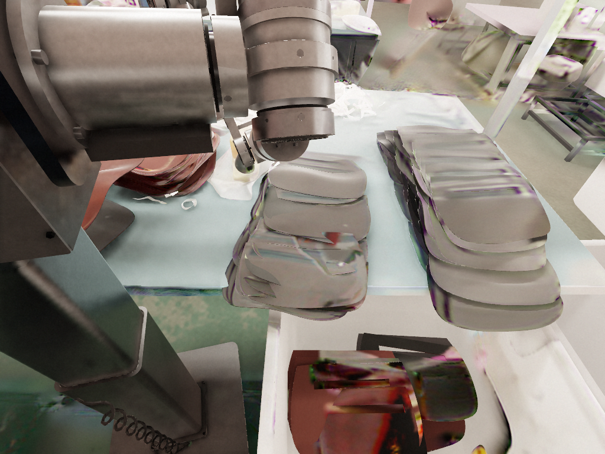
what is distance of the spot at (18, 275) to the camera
35.1 centimeters.
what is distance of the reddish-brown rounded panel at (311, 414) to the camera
72.8 centimeters.
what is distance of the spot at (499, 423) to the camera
84.1 centimeters.
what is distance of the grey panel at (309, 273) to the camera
73.5 centimeters.
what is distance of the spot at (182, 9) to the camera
26.7 centimeters.
